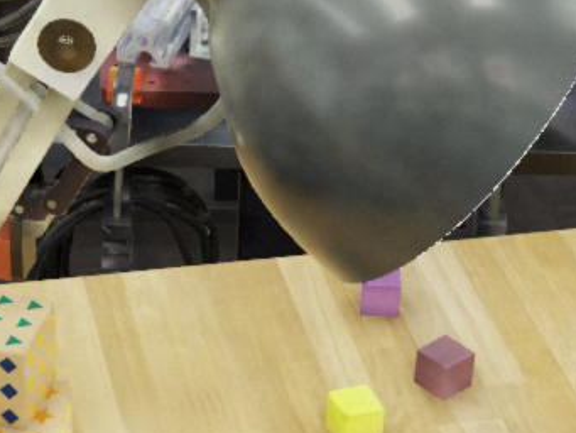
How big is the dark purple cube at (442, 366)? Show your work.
True span ≈ 4.2 cm
Edges: (417, 349), (471, 385)
Span in pixels = √((471 − 417)² + (385 − 349)²) = 65 px
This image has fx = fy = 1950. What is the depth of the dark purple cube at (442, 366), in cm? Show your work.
Depth = focal length × true span ÷ span in pixels = 1950 × 4.2 ÷ 65 = 126.0 cm
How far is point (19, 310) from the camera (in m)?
1.079
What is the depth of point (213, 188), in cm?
265.8
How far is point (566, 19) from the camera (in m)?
0.615
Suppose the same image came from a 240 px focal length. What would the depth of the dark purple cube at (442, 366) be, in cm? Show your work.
Depth = focal length × true span ÷ span in pixels = 240 × 4.2 ÷ 65 = 15.5 cm
